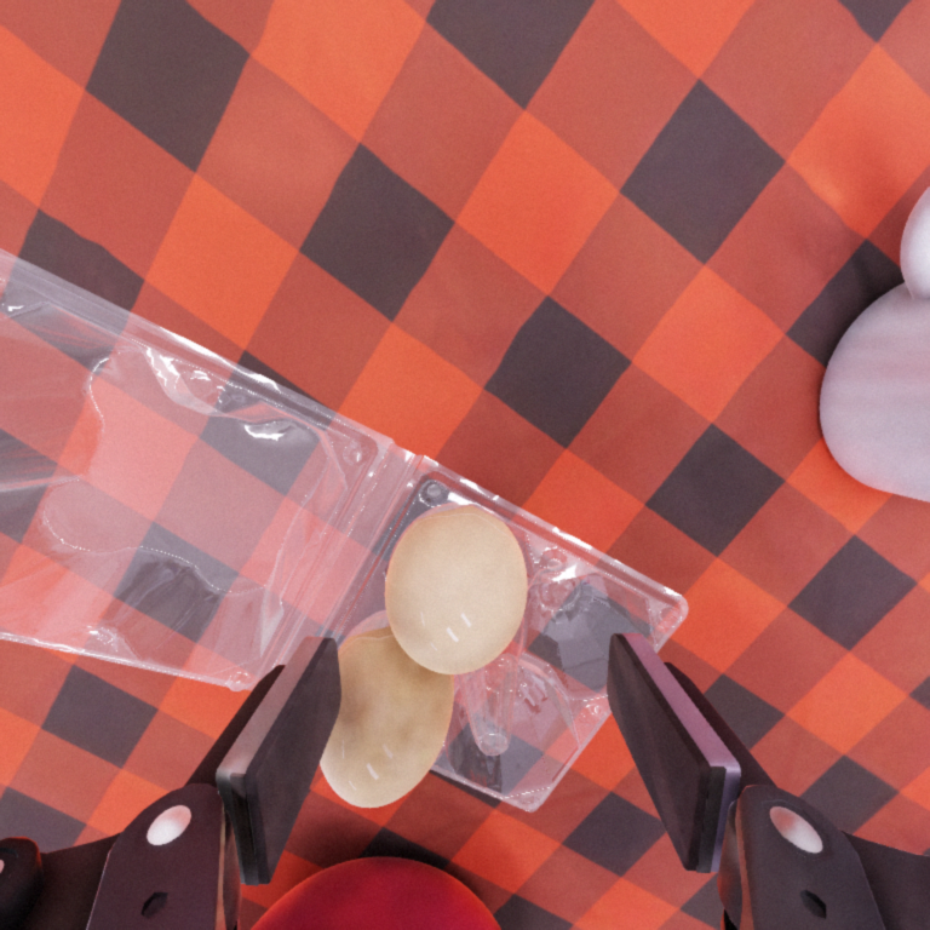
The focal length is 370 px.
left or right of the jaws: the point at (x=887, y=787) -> right
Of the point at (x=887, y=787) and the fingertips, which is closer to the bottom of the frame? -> the point at (x=887, y=787)
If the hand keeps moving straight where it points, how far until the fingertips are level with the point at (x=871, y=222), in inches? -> 2.0in
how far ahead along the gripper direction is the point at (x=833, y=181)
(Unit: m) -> 0.052m
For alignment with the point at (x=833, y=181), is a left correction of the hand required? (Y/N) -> N
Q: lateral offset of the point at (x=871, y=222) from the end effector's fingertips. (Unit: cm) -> right: 14.1cm
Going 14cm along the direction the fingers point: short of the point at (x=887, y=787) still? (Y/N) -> N
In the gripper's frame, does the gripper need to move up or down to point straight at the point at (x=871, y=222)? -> up
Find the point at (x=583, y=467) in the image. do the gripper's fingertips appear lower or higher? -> lower
